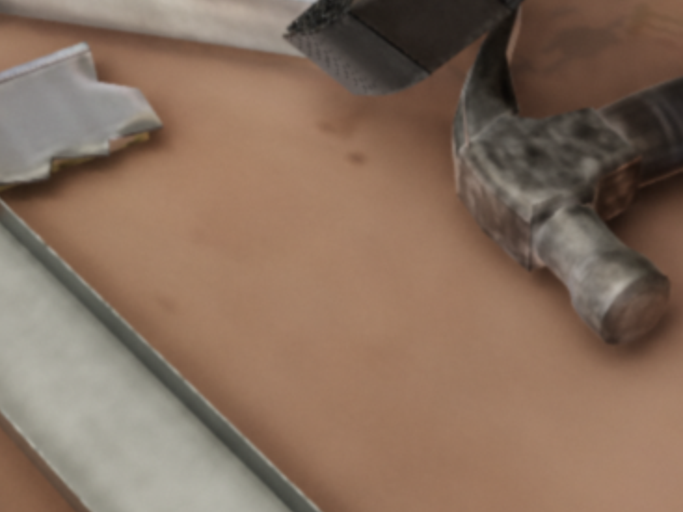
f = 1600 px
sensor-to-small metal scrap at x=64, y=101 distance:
44.8 cm
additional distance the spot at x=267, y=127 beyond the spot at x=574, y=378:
6.9 cm
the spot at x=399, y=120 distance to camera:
44.5 cm
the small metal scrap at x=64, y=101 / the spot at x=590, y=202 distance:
15.3 cm
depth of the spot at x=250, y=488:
35.9 cm
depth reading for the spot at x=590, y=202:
38.9 cm
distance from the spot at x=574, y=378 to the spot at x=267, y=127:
12.1 cm
